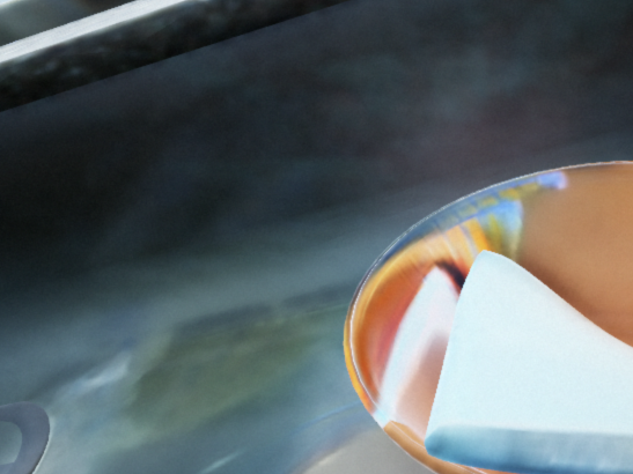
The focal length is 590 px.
Pixel (198, 97): less than 6 inches from camera? Answer: no
How far away from the viewer does pixel (279, 468) sit, in inches? Digits only. Answer: 9.0
Report the depth value at pixel (484, 24). I need it in inches. Digits only. Answer: 10.0
Check: pixel (38, 140) nearer than 7 inches to camera? Answer: no
Which is nearer to the camera, would you say: pixel (385, 83) or pixel (381, 308)? Answer: pixel (381, 308)
Work out how far pixel (400, 138) is from pixel (198, 97). I need it in inches. Digits only. Answer: 3.7
